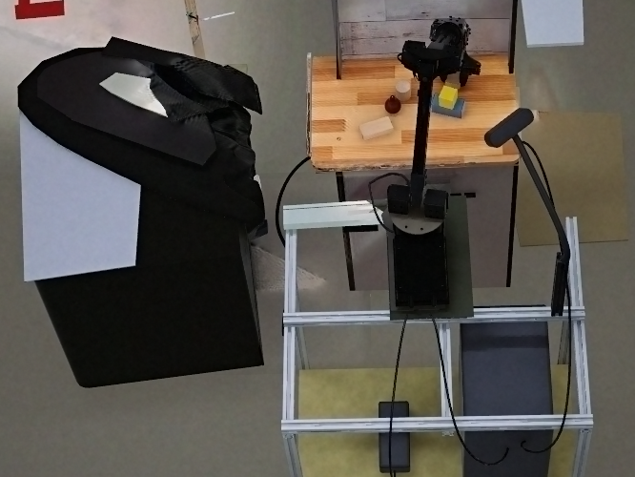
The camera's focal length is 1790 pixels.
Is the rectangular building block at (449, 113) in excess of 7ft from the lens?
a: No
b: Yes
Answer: b
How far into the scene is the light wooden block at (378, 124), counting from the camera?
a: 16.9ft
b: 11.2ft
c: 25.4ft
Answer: b
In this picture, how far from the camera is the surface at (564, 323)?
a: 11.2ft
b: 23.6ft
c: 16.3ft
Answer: a
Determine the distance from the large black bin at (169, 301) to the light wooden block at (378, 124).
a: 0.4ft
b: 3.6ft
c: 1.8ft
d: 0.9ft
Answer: c
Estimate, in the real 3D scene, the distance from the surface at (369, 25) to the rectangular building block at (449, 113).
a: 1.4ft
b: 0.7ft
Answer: b
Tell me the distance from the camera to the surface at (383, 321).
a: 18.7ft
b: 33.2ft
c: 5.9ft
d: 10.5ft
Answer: d
